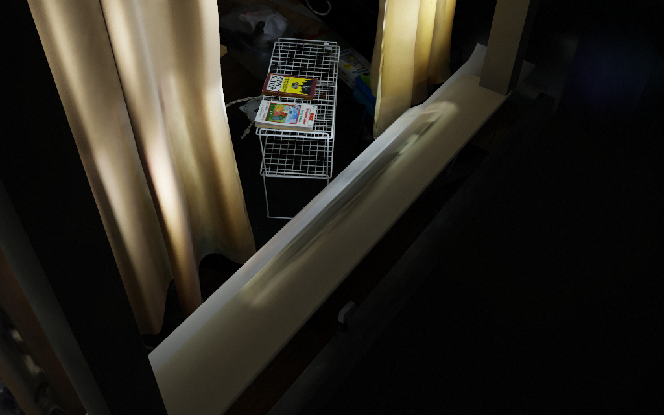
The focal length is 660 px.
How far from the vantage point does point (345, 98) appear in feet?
11.183

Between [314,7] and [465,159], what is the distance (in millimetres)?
1070

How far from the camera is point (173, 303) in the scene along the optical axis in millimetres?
2416

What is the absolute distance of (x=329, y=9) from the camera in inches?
129.35

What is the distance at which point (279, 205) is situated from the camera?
8.082 ft

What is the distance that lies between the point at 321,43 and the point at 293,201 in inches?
49.24

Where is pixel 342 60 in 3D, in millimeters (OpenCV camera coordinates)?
(53, -724, 3261)

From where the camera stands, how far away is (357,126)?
279.8cm

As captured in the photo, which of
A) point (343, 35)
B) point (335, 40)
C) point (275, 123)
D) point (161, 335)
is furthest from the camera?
point (335, 40)

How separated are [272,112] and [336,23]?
3.771 ft

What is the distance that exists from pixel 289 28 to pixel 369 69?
0.799 m

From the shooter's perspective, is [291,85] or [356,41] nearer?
[291,85]

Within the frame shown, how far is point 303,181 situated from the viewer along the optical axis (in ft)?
8.392

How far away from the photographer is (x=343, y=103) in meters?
2.906

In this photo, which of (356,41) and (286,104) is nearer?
(286,104)

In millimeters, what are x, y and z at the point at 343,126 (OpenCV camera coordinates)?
(51, -341, 2794)

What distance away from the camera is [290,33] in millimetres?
3799
